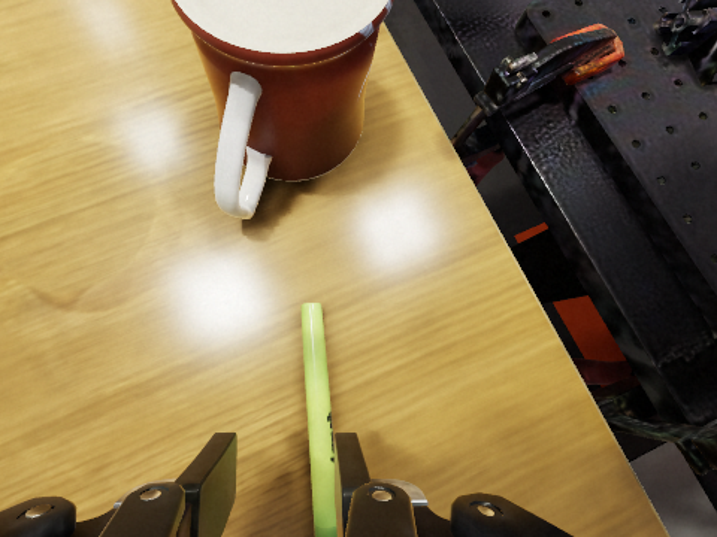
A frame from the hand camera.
camera-to-spot at (139, 190) distance: 19.7 cm.
the spot at (371, 387) depth from viewpoint: 19.3 cm.
depth at the spot at (632, 178): 22.9 cm.
the spot at (174, 55) observed depth: 22.1 cm.
the spot at (102, 308) z-depth: 17.9 cm.
